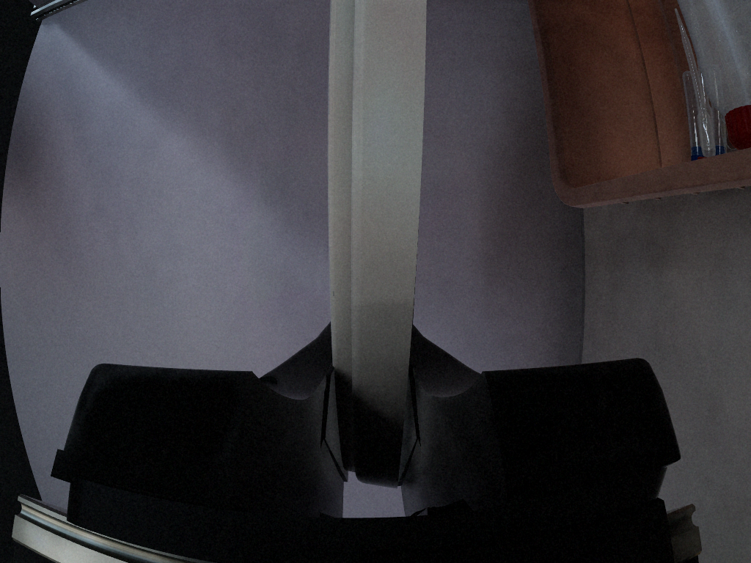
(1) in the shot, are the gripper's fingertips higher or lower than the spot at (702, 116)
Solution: Lower.
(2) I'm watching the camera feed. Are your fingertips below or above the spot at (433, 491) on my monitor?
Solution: Above.
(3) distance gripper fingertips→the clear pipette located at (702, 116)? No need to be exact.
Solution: Approximately 29cm.
